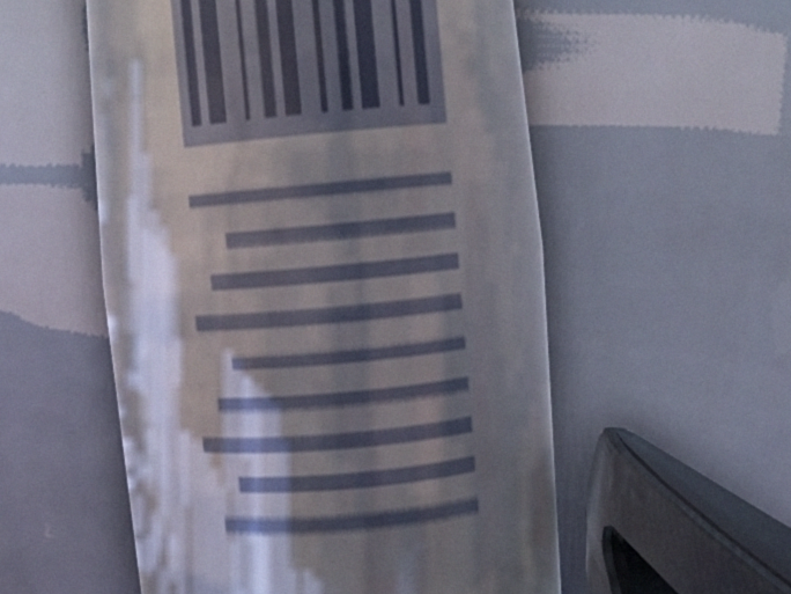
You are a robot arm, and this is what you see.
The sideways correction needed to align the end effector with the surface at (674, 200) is 6.4 centimeters to the right.
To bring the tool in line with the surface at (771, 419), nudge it right.
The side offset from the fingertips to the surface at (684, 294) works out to 6.5 centimeters to the right.
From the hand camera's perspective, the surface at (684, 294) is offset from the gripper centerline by 1.3 centimeters up.
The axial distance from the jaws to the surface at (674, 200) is 2.9 centimeters.
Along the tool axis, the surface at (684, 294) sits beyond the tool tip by 2.2 centimeters.
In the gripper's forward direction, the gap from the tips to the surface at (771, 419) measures 1.0 centimeters.
